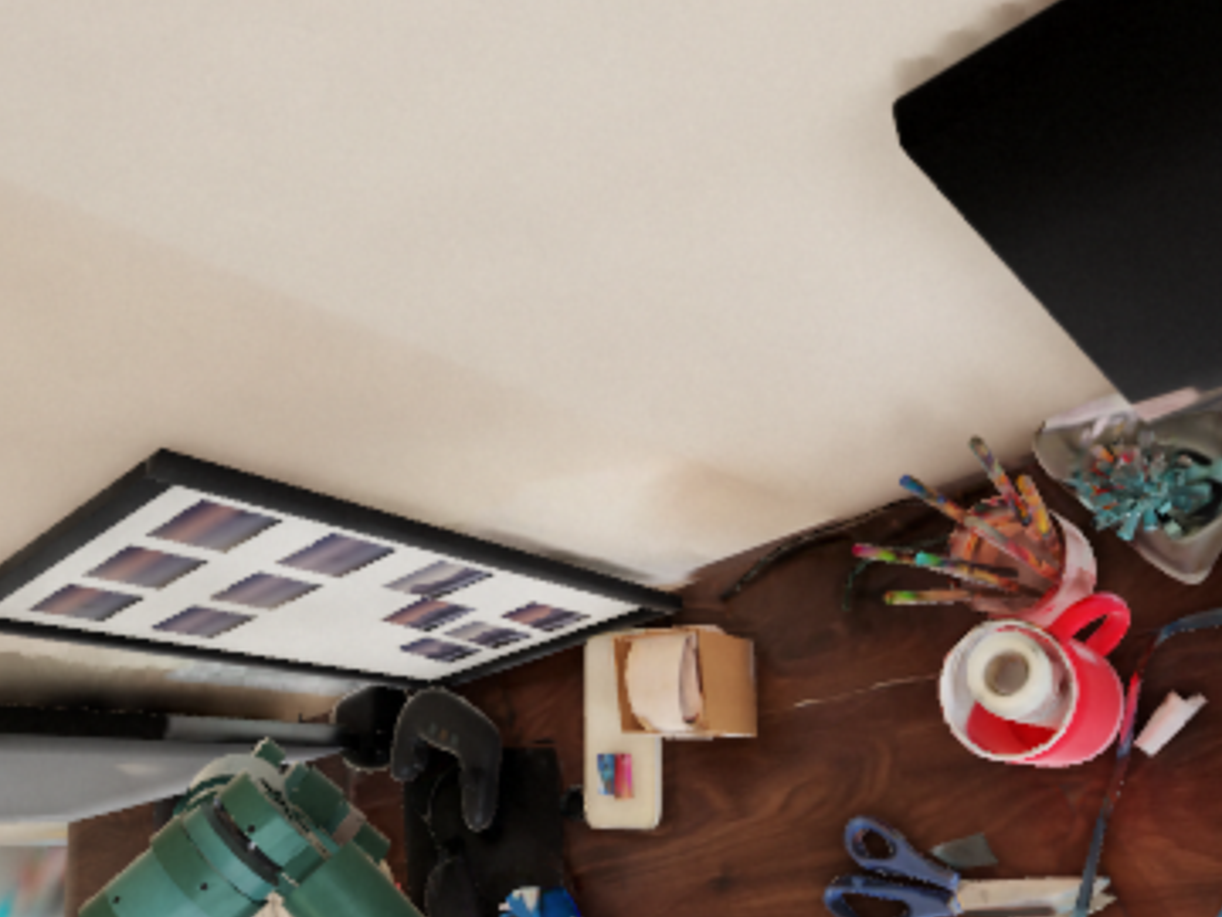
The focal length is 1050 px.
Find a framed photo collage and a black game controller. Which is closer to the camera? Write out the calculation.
Framed photo collage: at (164, 541), depth ≈ 67.5 cm
Black game controller: at (436, 714), depth ≈ 102.5 cm
Compare the depths: 67.5 < 102.5
Answer: framed photo collage
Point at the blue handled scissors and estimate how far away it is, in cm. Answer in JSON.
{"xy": [1057, 894], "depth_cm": 66.4}
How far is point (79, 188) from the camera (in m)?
0.375
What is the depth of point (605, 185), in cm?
40.6
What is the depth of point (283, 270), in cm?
43.3
